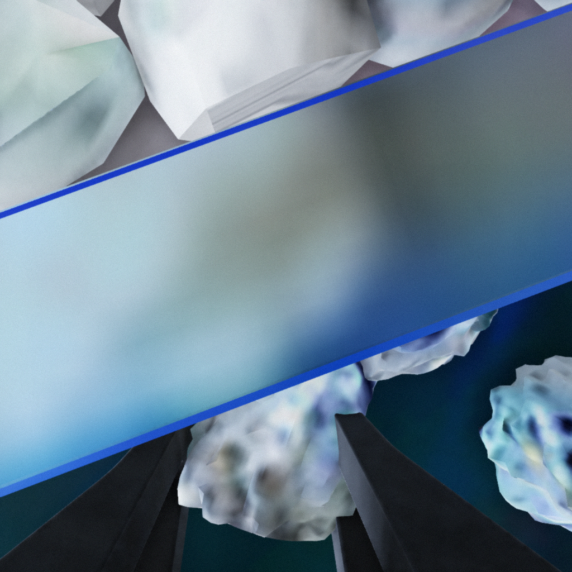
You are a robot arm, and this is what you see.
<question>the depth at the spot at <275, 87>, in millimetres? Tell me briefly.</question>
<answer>The camera is 66 millimeters from the spot at <275, 87>.</answer>
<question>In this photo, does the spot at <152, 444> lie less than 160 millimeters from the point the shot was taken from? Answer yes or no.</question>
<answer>yes</answer>
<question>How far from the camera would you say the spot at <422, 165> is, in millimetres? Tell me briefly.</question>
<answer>The camera is 43 millimeters from the spot at <422, 165>.</answer>
